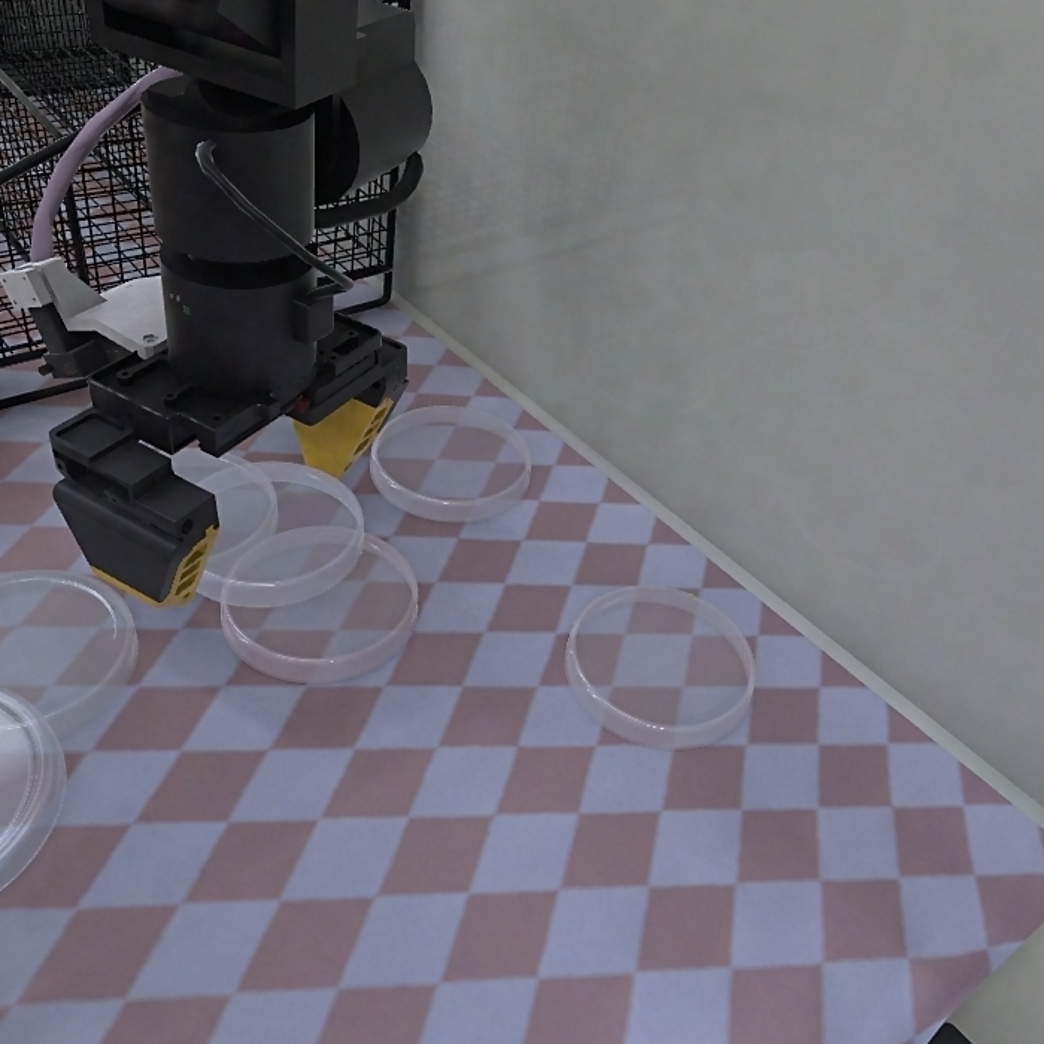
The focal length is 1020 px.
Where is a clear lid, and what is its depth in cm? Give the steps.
Position in the image: (328, 646)
Edge pixels: (244, 662), (415, 578)
Apparent span = √((415 - 244)² + (662 - 578)²) = 191 px
Actual span ≈ 8.1 cm
Depth = focal length · actual span / apparent span = 1020 · 8.1 / 191 = 43.3 cm
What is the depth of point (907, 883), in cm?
39.8
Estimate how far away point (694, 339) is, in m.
0.493
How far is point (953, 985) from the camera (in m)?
0.365
